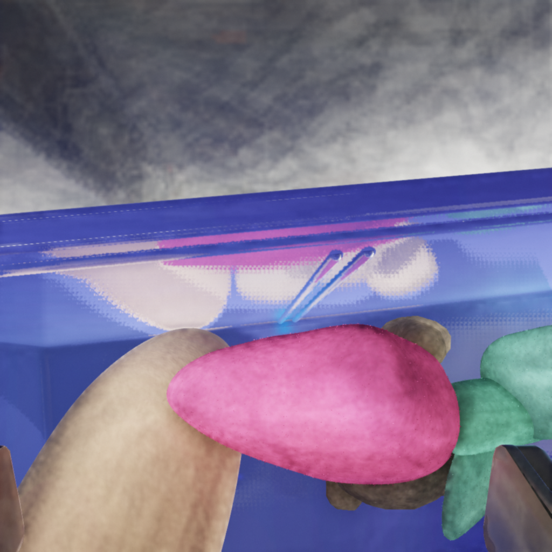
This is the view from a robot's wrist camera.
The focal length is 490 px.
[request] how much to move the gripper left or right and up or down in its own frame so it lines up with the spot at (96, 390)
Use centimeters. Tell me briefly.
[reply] The gripper should go 4.8 centimeters left and 1.1 centimeters down.
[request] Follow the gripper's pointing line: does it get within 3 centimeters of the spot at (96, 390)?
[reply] No
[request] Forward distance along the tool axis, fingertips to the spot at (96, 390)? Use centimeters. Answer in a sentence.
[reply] The fingertips would draw even with the spot at (96, 390) after a forward move of 4.1 centimeters.
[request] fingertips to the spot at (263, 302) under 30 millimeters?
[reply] No
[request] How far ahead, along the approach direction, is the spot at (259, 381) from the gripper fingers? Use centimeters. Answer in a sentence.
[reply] Projected onto the approach axis, the distance from the fingertips to the spot at (259, 381) comes to 1.7 centimeters.
